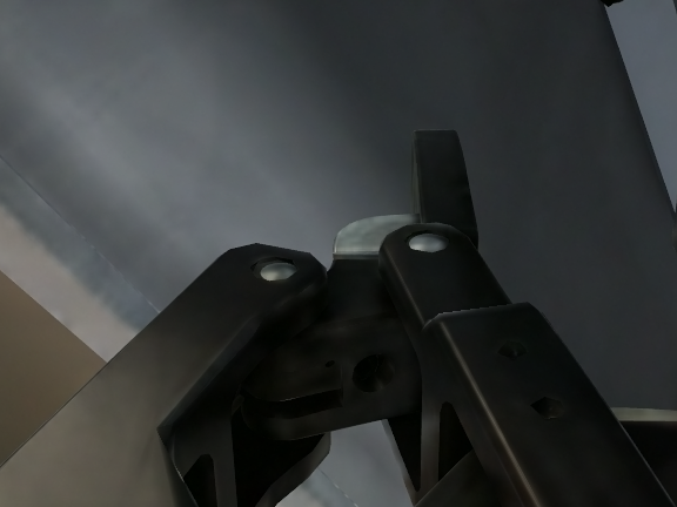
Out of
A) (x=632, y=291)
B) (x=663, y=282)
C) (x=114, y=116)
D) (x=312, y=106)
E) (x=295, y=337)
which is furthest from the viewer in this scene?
(x=663, y=282)

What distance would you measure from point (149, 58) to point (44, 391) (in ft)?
4.288

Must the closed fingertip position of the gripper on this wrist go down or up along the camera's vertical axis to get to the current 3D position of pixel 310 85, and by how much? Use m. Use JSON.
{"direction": "up", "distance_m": 0.024}

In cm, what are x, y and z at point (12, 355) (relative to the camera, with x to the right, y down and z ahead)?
(-42.2, 13.2, 133.1)

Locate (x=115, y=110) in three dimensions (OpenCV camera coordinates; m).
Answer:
(-0.037, -0.024, 0.171)

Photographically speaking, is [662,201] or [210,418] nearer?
[210,418]

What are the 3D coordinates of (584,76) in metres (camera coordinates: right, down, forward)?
(0.093, -0.067, 0.381)

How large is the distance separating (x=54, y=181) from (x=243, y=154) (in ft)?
0.161

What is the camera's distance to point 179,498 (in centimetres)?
8.6

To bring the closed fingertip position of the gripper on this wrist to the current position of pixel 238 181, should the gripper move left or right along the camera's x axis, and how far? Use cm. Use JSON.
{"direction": "left", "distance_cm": 5.8}

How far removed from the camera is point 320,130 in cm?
22.4

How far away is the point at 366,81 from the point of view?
24.2cm

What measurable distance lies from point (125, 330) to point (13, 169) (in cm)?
3.6

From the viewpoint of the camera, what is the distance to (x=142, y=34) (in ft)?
0.580

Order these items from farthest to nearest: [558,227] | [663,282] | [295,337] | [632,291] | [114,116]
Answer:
1. [663,282]
2. [632,291]
3. [558,227]
4. [114,116]
5. [295,337]

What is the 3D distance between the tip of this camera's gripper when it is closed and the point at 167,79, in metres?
0.072

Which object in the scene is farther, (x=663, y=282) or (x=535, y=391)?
(x=663, y=282)

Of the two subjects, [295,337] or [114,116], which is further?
[114,116]

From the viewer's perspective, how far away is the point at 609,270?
0.402 meters

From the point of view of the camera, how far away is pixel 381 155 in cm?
24.7

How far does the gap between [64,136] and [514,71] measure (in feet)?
0.632

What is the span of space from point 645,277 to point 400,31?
0.236 meters

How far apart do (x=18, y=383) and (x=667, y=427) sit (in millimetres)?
1411

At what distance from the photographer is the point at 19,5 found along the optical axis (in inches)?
6.06

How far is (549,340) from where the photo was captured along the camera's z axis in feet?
0.317

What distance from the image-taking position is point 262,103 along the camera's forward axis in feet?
0.676

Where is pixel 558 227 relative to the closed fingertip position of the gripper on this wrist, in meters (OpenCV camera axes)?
(0.039, 0.003, 0.185)
